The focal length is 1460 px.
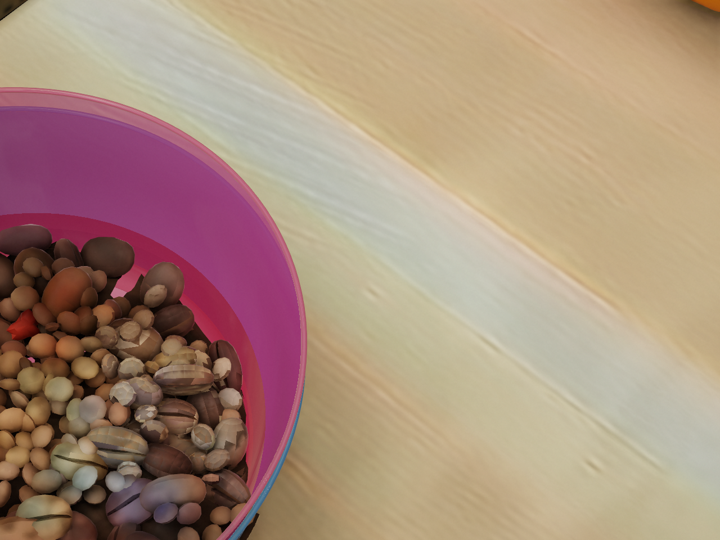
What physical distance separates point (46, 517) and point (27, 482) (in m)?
0.011

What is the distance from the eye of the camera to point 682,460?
0.321 metres

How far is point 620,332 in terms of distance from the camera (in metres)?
0.337

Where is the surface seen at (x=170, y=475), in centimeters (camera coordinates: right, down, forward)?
(-3.6, 3.9, 27.5)

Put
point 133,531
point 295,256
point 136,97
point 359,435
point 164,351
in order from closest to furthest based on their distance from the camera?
1. point 133,531
2. point 164,351
3. point 359,435
4. point 295,256
5. point 136,97

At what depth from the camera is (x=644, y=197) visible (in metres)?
0.358

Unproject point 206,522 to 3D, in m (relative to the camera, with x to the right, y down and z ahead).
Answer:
(-0.029, 0.048, 0.279)

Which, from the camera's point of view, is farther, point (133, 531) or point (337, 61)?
point (337, 61)

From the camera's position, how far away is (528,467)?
1.045ft

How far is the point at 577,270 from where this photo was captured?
0.346 metres

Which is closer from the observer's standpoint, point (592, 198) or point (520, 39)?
point (592, 198)

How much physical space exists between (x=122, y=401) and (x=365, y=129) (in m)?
0.110

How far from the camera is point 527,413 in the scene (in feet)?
1.068

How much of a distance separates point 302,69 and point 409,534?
0.423ft

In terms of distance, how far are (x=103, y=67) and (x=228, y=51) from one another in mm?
32

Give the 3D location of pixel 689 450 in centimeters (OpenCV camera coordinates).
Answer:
(7.3, 4.0, 32.2)

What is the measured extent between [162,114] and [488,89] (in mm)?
83

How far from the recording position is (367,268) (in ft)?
1.129

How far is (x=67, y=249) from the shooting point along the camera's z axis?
313 mm

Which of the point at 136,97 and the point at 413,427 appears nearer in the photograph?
the point at 413,427

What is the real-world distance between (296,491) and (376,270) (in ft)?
0.193

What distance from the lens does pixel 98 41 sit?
37.8cm

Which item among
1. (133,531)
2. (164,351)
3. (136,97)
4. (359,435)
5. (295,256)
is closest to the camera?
(133,531)
